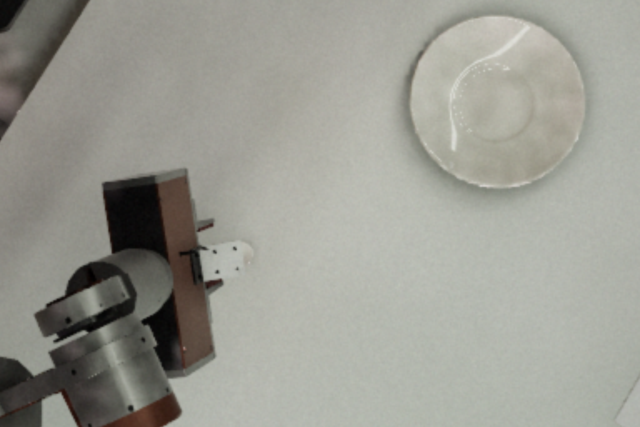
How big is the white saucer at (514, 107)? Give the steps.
Actual size ≈ 14.9 cm
Opposite edges: (410, 101), (585, 101)
Size in pixels = 585 - 410 = 175 px
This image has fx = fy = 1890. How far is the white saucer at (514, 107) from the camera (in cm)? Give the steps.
Depth = focal length × actual size / size in pixels = 1890 × 14.9 / 175 = 160.9 cm
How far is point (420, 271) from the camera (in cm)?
161.1
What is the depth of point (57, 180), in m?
1.628
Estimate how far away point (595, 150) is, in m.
1.623
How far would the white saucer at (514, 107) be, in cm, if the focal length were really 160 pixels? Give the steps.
Depth = focal length × actual size / size in pixels = 160 × 14.9 / 175 = 13.6 cm
